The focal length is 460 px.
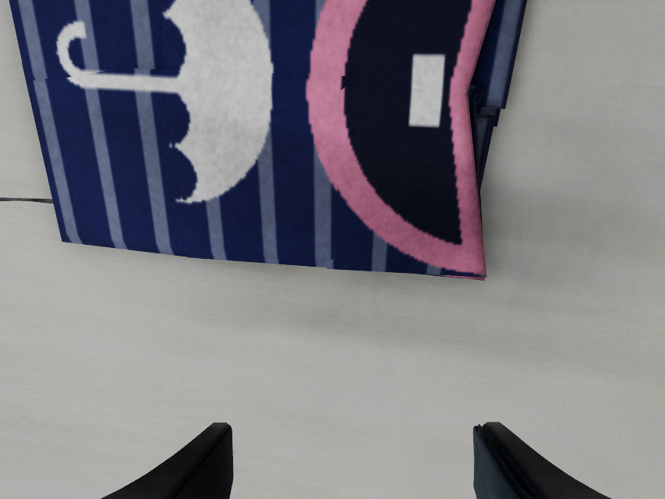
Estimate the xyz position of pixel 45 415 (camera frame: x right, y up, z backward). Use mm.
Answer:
(-196, -113, -325)

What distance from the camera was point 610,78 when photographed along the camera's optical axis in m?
0.197

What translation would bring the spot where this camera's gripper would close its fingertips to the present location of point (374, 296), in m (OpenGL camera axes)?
(0.016, 0.040, -0.109)

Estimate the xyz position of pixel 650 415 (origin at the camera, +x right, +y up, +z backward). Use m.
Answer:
(0.186, -0.098, -0.260)

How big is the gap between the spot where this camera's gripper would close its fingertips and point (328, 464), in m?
0.180

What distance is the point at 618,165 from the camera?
211mm

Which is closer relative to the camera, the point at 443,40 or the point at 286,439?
the point at 443,40

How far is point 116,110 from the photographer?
0.213 metres

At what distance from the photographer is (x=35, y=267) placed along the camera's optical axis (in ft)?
0.915

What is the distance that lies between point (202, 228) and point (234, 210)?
0.065 ft

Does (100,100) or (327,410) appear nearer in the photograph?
(100,100)

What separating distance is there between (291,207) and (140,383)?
17.4cm

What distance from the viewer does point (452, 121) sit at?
0.189 m

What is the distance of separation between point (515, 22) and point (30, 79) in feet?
0.712

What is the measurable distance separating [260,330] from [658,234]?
21.8cm

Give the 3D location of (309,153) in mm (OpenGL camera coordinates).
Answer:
(-10, 42, -202)

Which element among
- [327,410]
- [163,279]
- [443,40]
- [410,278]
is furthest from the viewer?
[327,410]

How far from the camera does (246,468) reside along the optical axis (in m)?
0.320

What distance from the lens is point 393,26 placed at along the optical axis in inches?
7.14

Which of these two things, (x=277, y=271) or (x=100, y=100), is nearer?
(x=100, y=100)

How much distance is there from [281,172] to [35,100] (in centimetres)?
12.2

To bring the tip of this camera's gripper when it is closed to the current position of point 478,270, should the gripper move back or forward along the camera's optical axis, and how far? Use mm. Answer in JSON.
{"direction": "forward", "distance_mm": 68}

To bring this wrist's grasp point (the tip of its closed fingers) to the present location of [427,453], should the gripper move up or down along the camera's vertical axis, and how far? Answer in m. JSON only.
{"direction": "down", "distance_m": 0.065}

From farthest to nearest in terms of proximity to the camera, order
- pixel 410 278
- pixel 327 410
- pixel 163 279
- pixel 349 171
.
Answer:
pixel 327 410 → pixel 163 279 → pixel 410 278 → pixel 349 171

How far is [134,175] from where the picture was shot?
0.223 meters

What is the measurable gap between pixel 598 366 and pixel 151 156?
0.260m

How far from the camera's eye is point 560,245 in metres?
0.229
